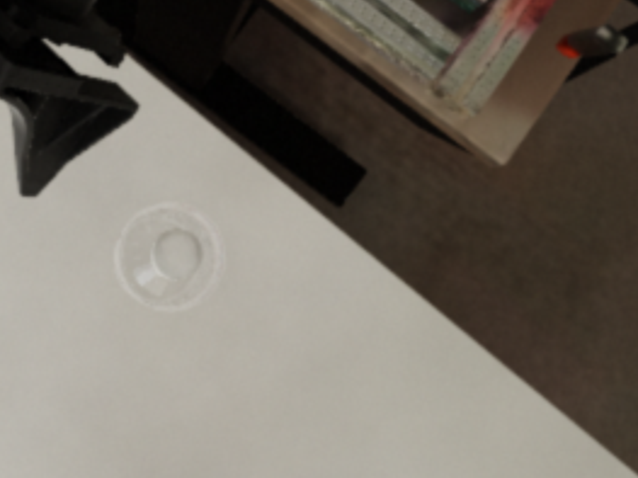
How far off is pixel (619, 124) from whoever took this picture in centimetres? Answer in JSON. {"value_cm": 165.0}
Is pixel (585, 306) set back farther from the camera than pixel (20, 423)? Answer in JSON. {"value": true}
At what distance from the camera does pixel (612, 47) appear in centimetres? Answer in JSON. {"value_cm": 77.4}
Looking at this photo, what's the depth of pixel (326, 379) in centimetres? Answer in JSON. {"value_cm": 77.8}
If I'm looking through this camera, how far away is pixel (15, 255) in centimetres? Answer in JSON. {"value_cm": 73.2}
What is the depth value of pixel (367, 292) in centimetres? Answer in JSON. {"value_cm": 78.7}
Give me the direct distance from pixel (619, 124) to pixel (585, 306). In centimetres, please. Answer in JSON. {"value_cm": 28.3}
